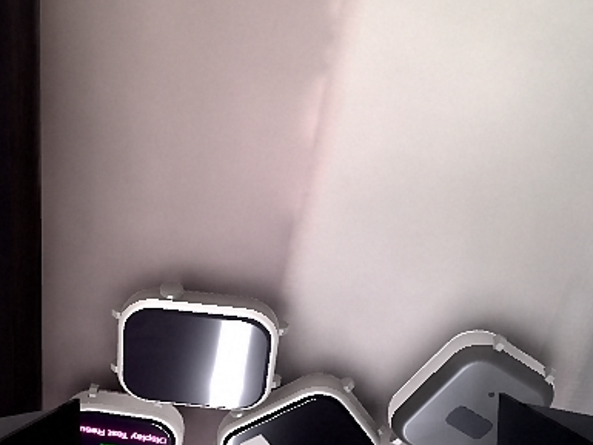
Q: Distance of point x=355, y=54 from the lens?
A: 21.0 centimetres
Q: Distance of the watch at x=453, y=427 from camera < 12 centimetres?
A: no
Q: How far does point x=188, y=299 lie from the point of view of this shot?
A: 23.7 centimetres
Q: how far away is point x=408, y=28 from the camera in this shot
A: 20.6 centimetres
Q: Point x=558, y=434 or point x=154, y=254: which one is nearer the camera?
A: point x=558, y=434
